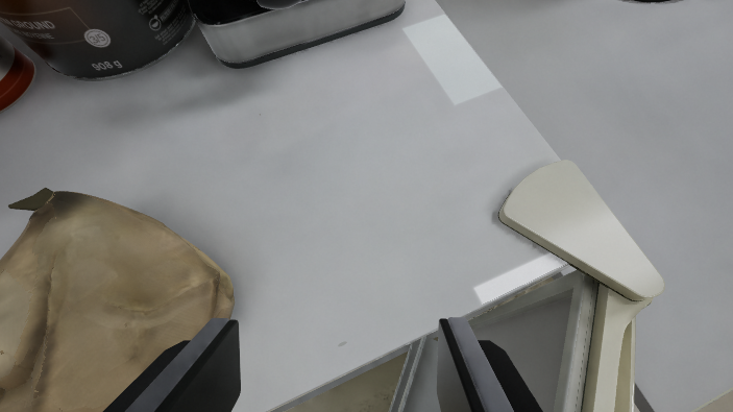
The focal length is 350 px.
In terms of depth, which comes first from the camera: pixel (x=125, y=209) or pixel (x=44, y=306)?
pixel (x=44, y=306)
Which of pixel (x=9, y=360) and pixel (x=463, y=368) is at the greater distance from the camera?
pixel (x=9, y=360)
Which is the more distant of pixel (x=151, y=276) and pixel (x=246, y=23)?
pixel (x=246, y=23)
